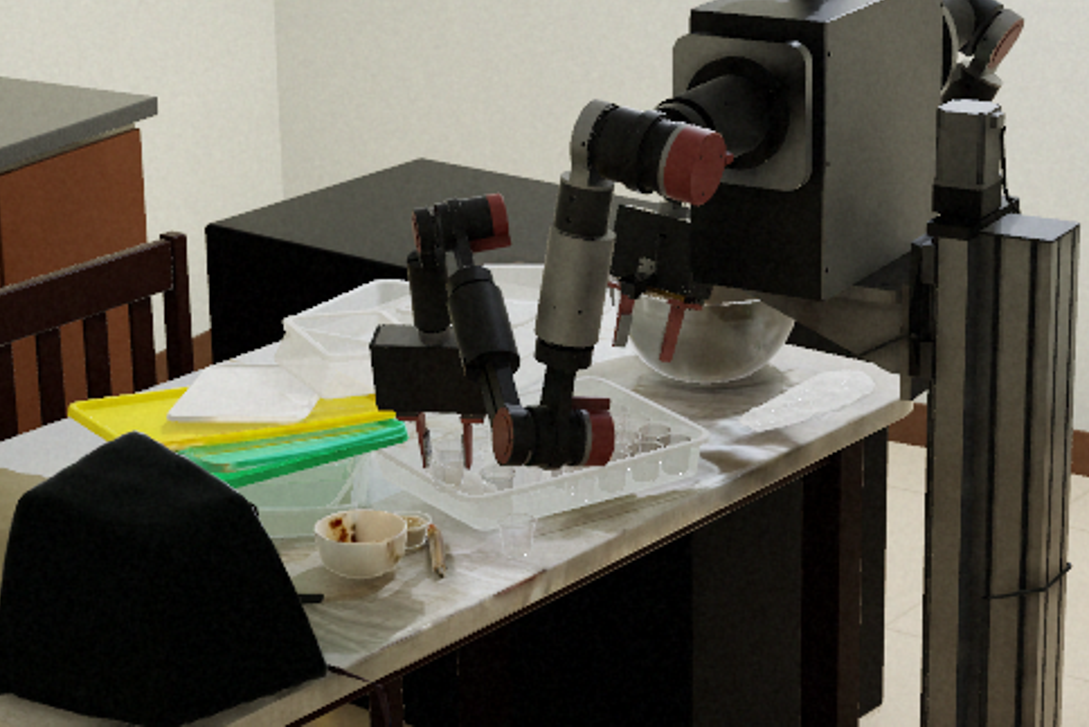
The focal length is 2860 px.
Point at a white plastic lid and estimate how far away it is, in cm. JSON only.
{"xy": [214, 395], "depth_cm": 344.7}
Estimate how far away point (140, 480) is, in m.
2.91
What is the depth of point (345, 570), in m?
3.15
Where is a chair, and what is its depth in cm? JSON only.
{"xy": [109, 289], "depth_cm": 386.2}
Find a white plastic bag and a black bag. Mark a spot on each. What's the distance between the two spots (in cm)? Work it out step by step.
White plastic bag: at (833, 395), depth ≈ 367.4 cm
Black bag: at (174, 608), depth ≈ 279.7 cm
Gap across the image ≈ 79.1 cm
Depth gap = 367.4 - 279.7 = 87.7 cm
Total distance = sqrt(gap across the image^2 + depth gap^2) = sqrt(79.1^2 + 87.7^2) = 118.1 cm
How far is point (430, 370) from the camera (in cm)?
314.0
